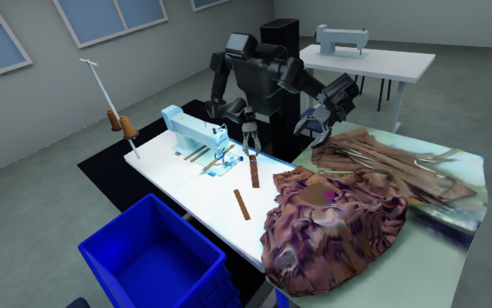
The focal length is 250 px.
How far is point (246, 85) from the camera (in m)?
1.391
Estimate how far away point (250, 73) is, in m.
1.305
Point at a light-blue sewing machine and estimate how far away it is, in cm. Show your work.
Pixel: (189, 132)
Edges: (163, 116), (238, 162)
Size in pixels = √((238 − 163)² + (162 − 116)²) = 88 px
Actual size ≈ 53.8 cm
Distance from the camera = focal length × actual size / size in pixels = 250 × 53.8 / 88 = 152.8 cm
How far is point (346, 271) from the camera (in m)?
0.845
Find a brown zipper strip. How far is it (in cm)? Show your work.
Pixel: (253, 163)
Edges: (252, 154), (256, 187)
Size in pixels = √((256 − 252)² + (187 − 154)²) = 33 px
Actual size ≈ 17.2 cm
Distance from the camera = focal length × actual size / size in pixels = 250 × 17.2 / 33 = 130.3 cm
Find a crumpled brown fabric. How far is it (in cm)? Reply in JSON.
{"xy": [396, 212], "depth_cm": 93.3}
